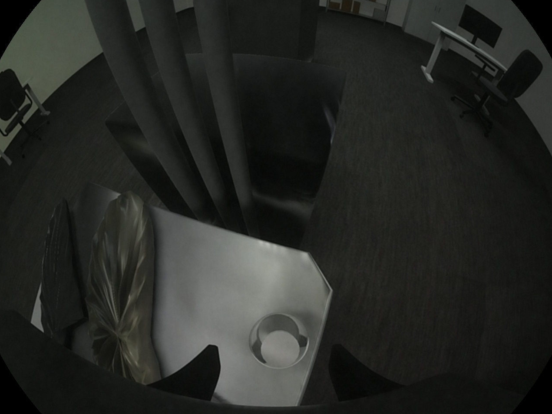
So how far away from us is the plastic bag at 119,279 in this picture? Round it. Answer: 27cm.
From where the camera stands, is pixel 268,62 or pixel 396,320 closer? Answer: It looks like pixel 268,62 is nearer.
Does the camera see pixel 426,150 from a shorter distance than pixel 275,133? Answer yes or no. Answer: No.
